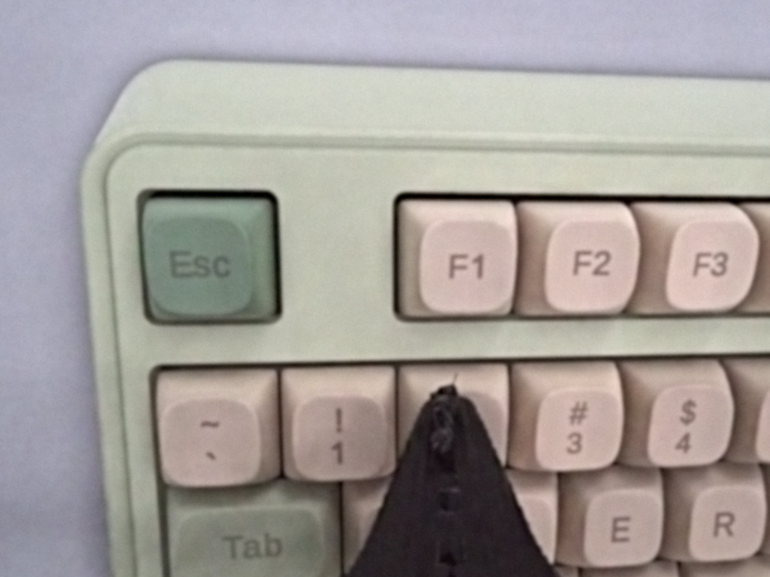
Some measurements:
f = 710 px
Operator: What is the separation between the fingertips and the spot at pixel (x=6, y=290)?
Robot: About 90 mm.
Operator: Exercise: find the lateral displacement from the fingertips to the spot at pixel (x=756, y=180).
Robot: 51 mm to the right.
Operator: Work out how far left or right the spot at pixel (x=555, y=80) is from the claw.
Robot: 21 mm to the right.
Operator: how much further does the gripper need to advance to be level with the spot at pixel (x=555, y=80)
Robot: About 67 mm.
Operator: Forward distance along the approach axis, fingertips to the spot at pixel (x=756, y=180)?
Robot: About 37 mm.
